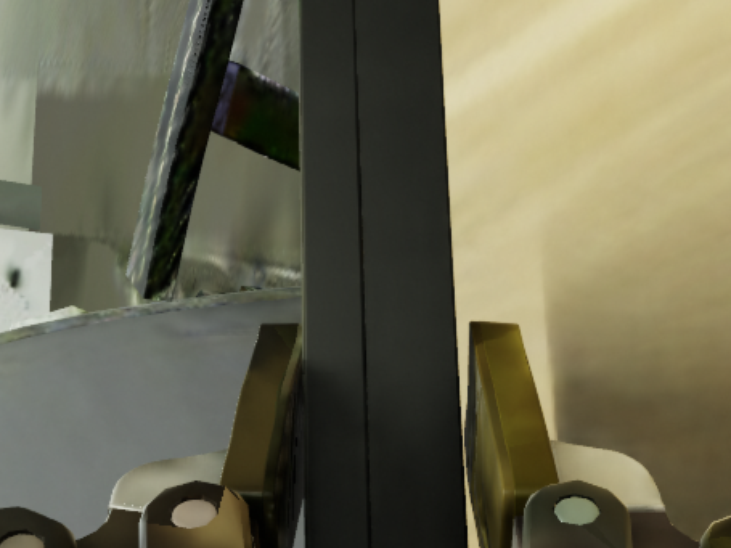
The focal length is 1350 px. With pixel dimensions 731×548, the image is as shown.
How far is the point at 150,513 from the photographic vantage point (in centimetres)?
14.7

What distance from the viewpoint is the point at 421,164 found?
0.612 feet

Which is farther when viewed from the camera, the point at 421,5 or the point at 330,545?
the point at 421,5

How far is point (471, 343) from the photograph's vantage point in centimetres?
18.3

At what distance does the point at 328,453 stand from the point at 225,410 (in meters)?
0.564

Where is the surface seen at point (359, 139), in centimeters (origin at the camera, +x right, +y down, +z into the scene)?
(-0.1, -1.9, 18.7)

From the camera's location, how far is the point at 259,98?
2.602 feet

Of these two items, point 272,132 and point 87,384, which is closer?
point 87,384

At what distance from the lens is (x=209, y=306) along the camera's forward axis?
2.745 feet

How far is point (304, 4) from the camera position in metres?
0.193

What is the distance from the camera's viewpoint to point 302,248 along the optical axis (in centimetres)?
18.2

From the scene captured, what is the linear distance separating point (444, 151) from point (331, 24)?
0.082 ft

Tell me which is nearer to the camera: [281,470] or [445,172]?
[281,470]

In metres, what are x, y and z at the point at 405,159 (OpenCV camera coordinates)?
(0.006, -0.016, 0.187)

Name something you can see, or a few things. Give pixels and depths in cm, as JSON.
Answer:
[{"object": "black flat square box", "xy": [399, 397], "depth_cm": 17.7}]

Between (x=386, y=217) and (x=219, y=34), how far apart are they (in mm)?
586

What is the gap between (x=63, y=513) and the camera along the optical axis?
646 mm
